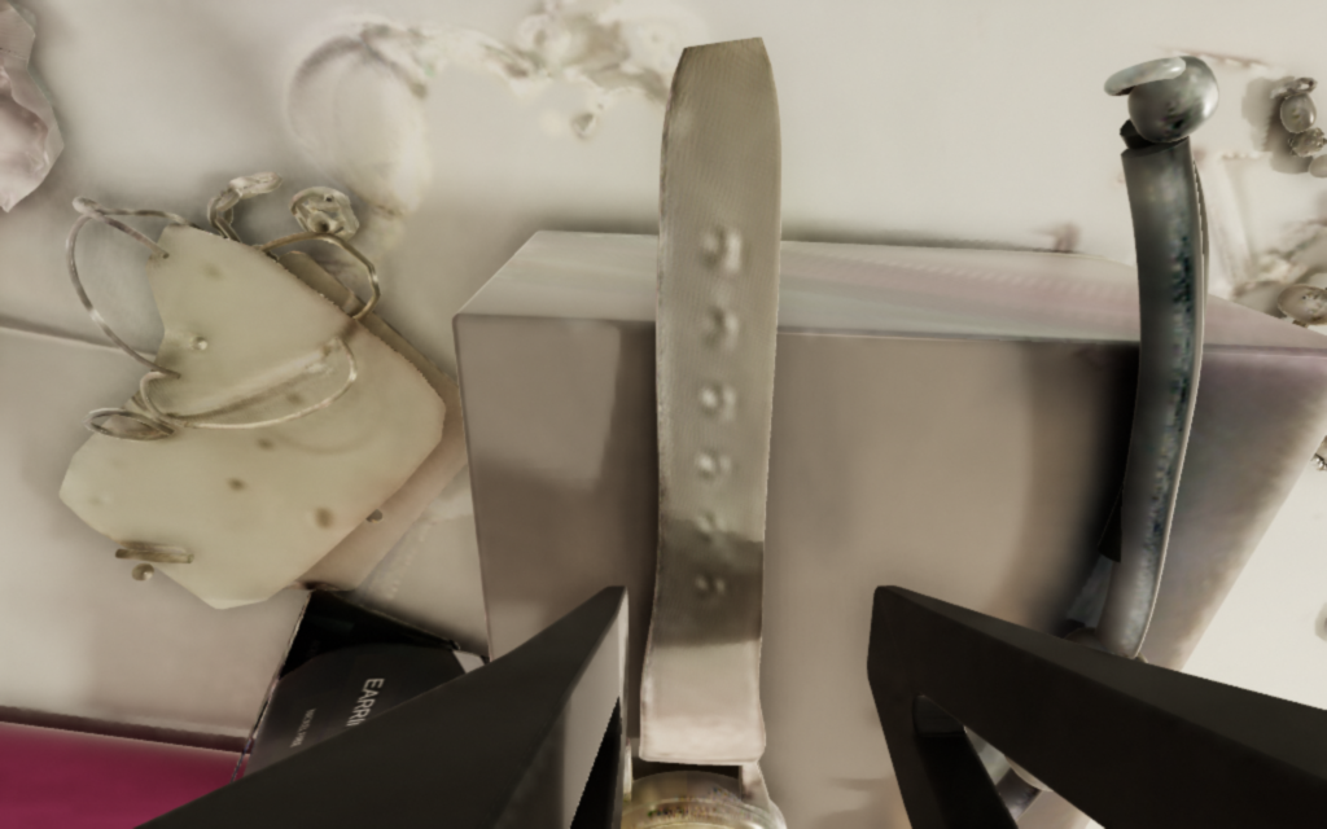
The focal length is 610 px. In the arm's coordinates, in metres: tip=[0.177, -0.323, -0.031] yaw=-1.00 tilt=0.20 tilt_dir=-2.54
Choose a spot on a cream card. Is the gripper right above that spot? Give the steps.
Cream card: at (259, 411)
Spot straight below the gripper: (745, 606)
Offset right in the image ≈ -0.096 m
Offset up in the image ≈ 0.007 m
Image right, in the arm's axes = (cos(yaw), sin(yaw)) = (cos(-1.00), sin(-1.00)) = (0.540, -0.841)
Image up, in the arm's axes = (-sin(yaw), cos(yaw)) = (0.841, 0.540)
Move = offset right · image right + offset up · image up = -0.096 · (0.540, -0.841) + 0.007 · (0.841, 0.540) = (-0.046, 0.085) m
Target = tip + move = (0.177, -0.323) + (-0.046, 0.085) = (0.131, -0.238) m
Distance to move = √((-0.046)² + 0.085²) = 0.097 m
Lined up (within 0.02 m)? 0.097 ≥ 0.02, so no
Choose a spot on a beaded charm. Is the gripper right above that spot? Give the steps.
Beaded charm: at (1304, 143)
Spot straight below the gripper: (745, 606)
Offset right in the image ≈ 0.110 m
Offset up in the image ≈ 0.059 m
Image right, in the arm's axes = (cos(yaw), sin(yaw)) = (cos(-1.00), sin(-1.00)) = (0.540, -0.841)
Image up, in the arm's axes = (-sin(yaw), cos(yaw)) = (0.841, 0.540)
Move = offset right · image right + offset up · image up = 0.110 · (0.540, -0.841) + 0.059 · (0.841, 0.540) = (0.109, -0.061) m
Target = tip + move = (0.177, -0.323) + (0.109, -0.061) = (0.286, -0.384) m
Distance to move = √(0.109² + (-0.061)²) = 0.125 m
Lined up (within 0.02 m)? 0.125 ≥ 0.02, so no
